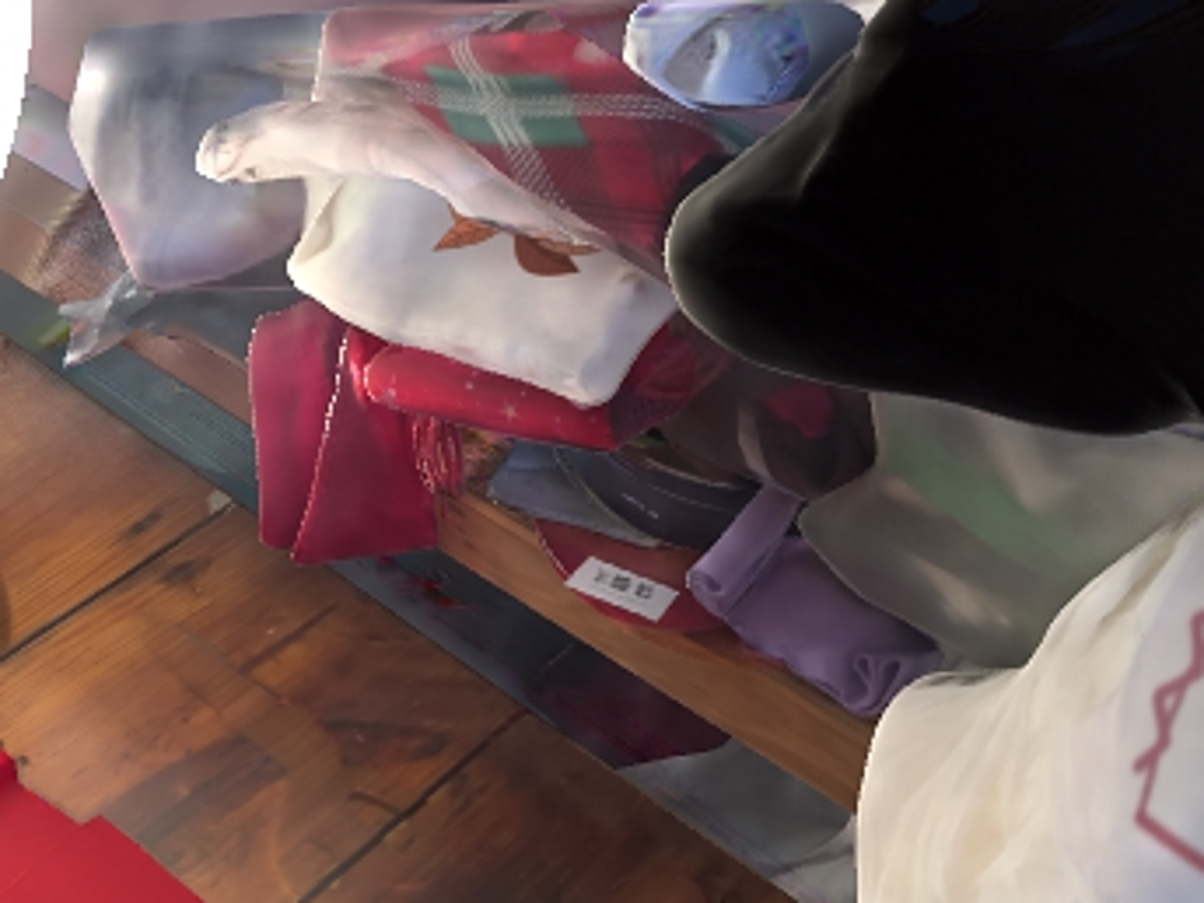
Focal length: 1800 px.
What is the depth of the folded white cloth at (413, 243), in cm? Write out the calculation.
Physical size ≈ 17.8 cm
Endpoints: (224, 119), (622, 379)
Size in pixels = √((622 − 224)² + (379 − 119)²) = 475 px
Depth = focal length × physical size ÷ size in pixels = 1800 × 17.8 ÷ 475 = 67.5 cm
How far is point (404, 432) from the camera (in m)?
0.761
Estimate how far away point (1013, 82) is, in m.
0.526
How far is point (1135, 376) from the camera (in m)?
0.523
